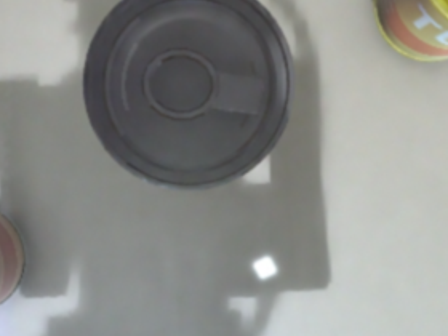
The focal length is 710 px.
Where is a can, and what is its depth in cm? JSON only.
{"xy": [194, 125], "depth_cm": 18.3}
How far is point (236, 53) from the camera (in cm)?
18.0
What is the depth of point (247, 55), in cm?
18.0
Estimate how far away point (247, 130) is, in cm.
18.1
